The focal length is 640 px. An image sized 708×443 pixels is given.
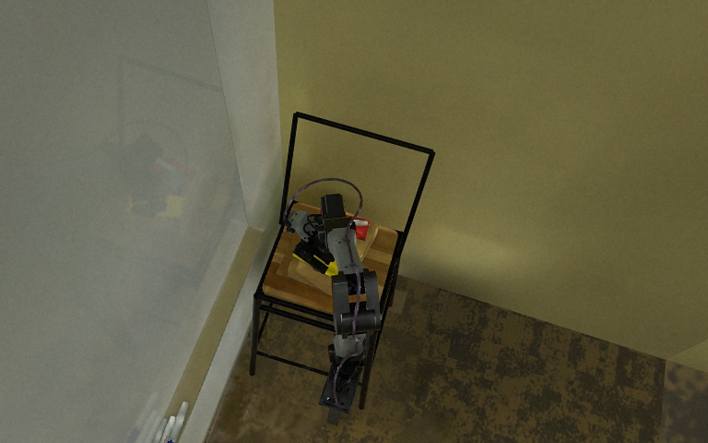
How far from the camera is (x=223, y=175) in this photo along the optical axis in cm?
144.9

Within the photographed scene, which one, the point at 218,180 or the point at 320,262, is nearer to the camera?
the point at 218,180

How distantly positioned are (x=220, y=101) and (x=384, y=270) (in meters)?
0.75

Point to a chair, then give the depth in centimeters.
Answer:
(387, 271), 182.0 centimeters

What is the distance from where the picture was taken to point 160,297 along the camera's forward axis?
4.218 ft

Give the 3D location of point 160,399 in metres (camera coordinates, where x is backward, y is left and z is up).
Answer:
(-1.505, 0.455, -0.418)

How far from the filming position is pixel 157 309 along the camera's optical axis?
4.220ft

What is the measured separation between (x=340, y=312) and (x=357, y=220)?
52.5cm

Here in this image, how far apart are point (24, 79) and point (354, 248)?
0.81m

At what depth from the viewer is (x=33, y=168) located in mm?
727

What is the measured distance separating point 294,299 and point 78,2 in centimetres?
115.3

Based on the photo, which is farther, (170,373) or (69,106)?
(170,373)

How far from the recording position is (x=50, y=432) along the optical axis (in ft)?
3.21

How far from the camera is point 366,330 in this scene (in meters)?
1.30

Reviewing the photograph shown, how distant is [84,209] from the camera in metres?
0.87

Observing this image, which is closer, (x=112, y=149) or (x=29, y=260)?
(x=29, y=260)

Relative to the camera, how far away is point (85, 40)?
29.52 inches

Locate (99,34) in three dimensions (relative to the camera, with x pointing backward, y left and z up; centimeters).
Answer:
(-77.5, 30.9, 22.7)
